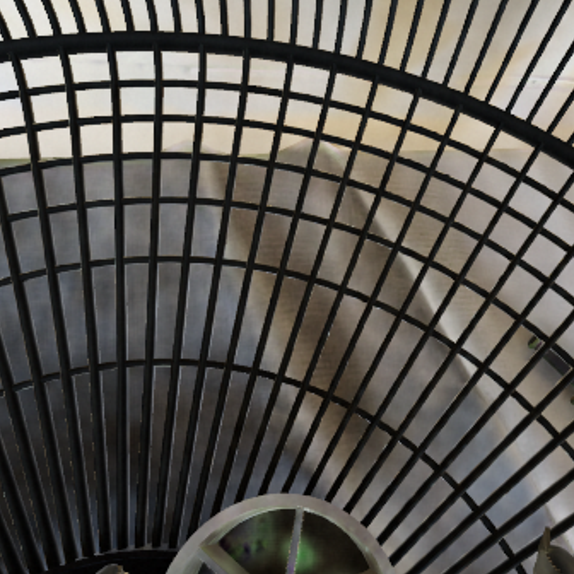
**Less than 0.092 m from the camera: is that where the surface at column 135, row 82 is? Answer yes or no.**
no

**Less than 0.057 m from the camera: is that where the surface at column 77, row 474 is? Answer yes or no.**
no

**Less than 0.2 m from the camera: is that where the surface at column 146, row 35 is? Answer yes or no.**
yes

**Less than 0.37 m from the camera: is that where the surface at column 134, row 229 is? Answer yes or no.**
yes

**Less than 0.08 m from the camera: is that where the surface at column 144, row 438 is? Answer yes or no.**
no

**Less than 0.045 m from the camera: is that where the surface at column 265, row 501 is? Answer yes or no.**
no

